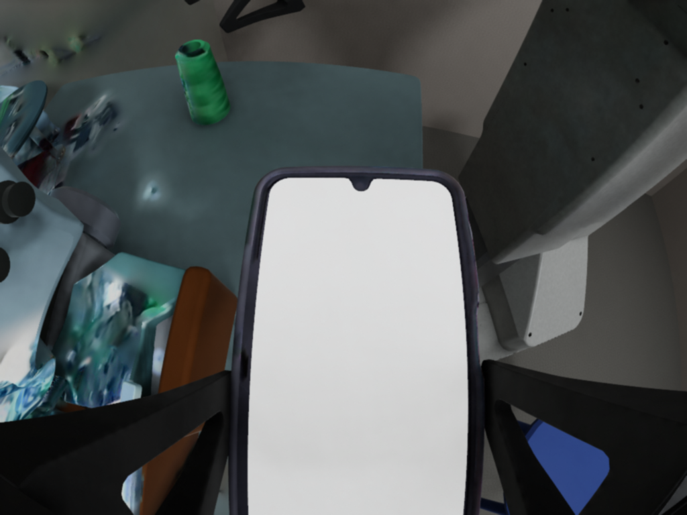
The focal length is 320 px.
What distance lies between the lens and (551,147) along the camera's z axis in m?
0.280

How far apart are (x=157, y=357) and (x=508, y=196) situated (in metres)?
0.425

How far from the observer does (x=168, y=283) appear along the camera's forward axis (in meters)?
0.206

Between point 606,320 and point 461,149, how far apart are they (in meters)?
0.985

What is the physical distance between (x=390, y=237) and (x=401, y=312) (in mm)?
26

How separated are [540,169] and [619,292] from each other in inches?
51.29

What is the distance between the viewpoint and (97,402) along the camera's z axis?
153 millimetres

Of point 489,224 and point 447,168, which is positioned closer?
point 489,224

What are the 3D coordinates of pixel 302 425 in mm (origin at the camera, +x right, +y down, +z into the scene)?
(-12, 50, 86)

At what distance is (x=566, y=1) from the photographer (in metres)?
0.181

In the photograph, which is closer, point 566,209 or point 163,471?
point 163,471

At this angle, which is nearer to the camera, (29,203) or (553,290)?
(29,203)

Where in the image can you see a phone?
(364,287)

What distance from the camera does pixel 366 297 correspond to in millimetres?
100

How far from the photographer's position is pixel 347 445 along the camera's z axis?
8.4 cm

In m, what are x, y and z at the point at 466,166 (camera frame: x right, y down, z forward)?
(0.194, -0.143, 0.469)

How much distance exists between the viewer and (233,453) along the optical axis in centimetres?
8.1

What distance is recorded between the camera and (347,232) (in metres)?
0.109
